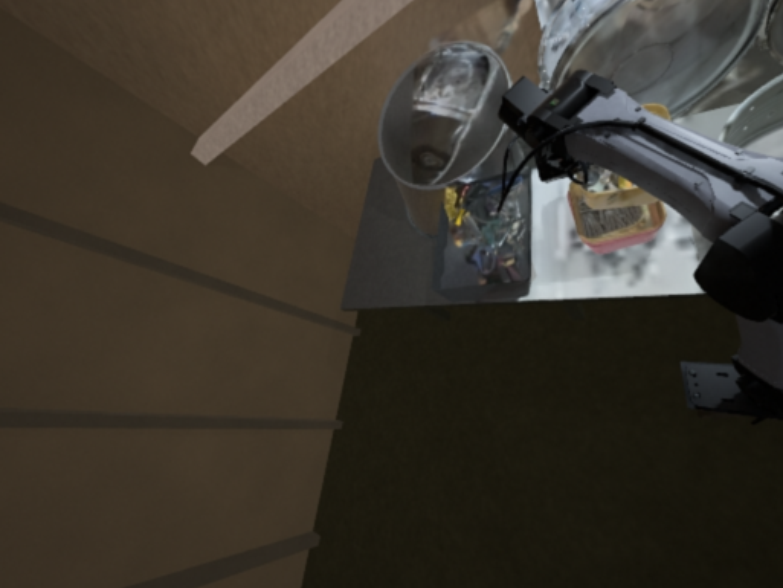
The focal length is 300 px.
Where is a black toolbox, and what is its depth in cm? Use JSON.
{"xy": [452, 278], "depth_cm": 86.1}
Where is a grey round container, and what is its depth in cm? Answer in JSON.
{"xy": [423, 132], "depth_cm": 94.2}
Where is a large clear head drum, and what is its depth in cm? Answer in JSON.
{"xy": [687, 38], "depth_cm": 57.1}
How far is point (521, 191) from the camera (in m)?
0.818
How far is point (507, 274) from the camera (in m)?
0.751
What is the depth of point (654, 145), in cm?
28.0
